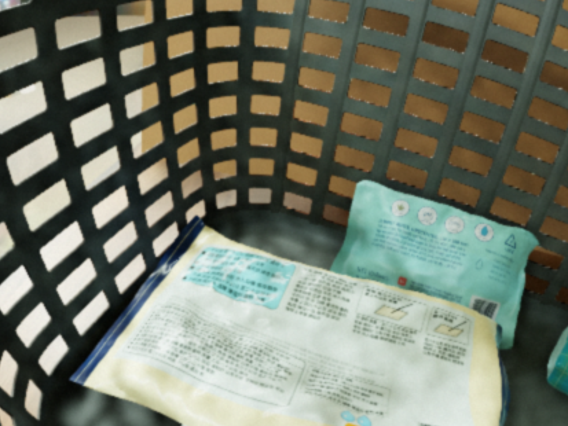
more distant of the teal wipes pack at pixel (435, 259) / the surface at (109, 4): The teal wipes pack at pixel (435, 259).
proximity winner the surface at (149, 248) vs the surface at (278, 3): The surface at (149, 248).
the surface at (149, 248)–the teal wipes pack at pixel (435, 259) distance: 17cm.
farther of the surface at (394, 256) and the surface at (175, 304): The surface at (394, 256).
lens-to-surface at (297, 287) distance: 22cm.
